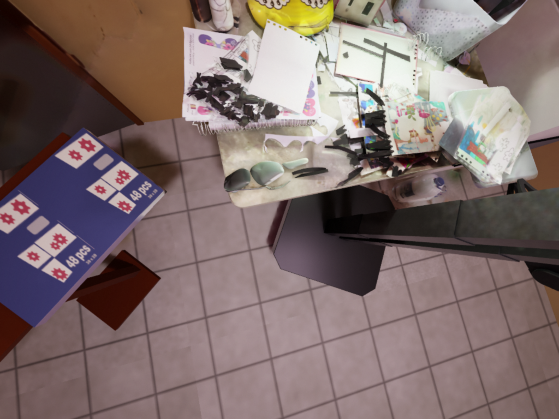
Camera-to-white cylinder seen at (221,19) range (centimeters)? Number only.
41.8
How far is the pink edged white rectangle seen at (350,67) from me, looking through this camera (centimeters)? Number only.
45.8
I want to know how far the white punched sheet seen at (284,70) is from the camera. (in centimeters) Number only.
40.9
